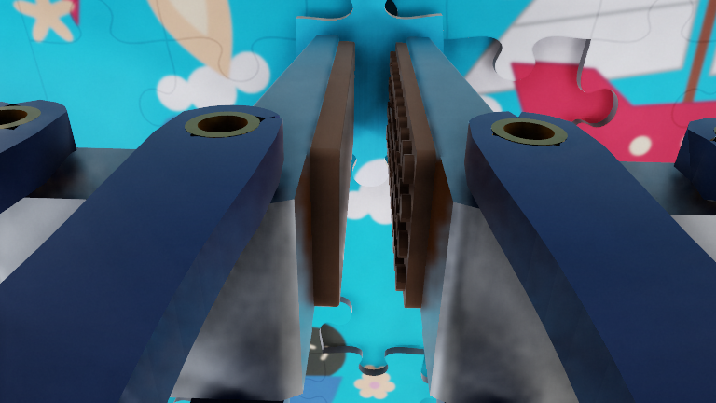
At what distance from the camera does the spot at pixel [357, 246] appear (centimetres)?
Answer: 12.6 centimetres
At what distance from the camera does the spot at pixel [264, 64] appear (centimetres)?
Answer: 10.3 centimetres
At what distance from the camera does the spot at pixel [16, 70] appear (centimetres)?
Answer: 10.5 centimetres
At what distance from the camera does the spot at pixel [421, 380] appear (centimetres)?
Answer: 14.4 centimetres
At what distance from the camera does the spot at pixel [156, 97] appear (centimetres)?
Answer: 10.7 centimetres
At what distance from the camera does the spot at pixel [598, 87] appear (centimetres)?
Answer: 10.4 centimetres
